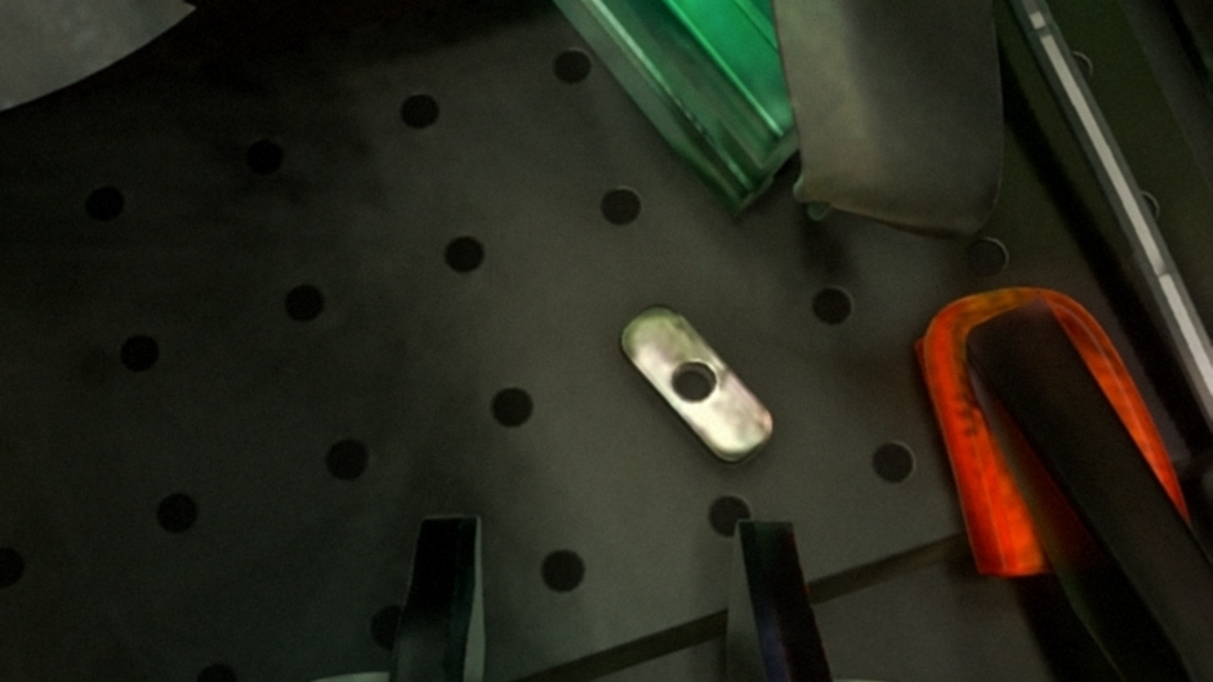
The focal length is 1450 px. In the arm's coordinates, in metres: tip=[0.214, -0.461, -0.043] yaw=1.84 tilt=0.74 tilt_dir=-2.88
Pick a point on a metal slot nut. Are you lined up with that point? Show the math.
Metal slot nut: at (735, 431)
Spot straight below the gripper: (593, 612)
Error right in the picture ~ 0.021 m
Error up in the picture ~ 0.025 m
Picture right, in the arm's axes = (cos(yaw), sin(yaw)) = (cos(1.84), sin(1.84)) = (-0.266, 0.964)
Picture up, in the arm's axes = (-sin(yaw), cos(yaw)) = (-0.964, -0.266)
Move = error right * picture right + error up * picture up = 0.021 * (-0.266, 0.964) + 0.025 * (-0.964, -0.266) = (-0.030, 0.014) m
Goal = tip + move = (0.214, -0.461) + (-0.030, 0.014) = (0.184, -0.447) m
Distance to move = sqrt((-0.030)**2 + 0.014**2) = 0.033 m
Lined up (within 0.02 m)? 0.033 >= 0.02, so no
